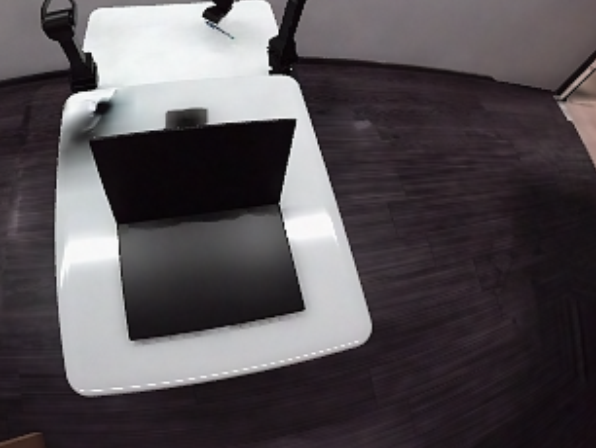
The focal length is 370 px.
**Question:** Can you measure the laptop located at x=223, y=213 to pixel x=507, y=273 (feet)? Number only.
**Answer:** 5.8

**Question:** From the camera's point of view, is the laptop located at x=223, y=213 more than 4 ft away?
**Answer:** No.

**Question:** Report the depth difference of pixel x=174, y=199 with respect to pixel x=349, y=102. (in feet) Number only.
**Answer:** -4.4

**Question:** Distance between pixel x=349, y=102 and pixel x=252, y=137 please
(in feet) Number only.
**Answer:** 5.1

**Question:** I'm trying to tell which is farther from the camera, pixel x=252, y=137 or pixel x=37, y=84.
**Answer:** pixel x=37, y=84

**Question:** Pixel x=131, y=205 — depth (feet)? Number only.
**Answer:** 2.3

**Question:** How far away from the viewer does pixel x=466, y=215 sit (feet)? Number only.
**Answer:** 6.4

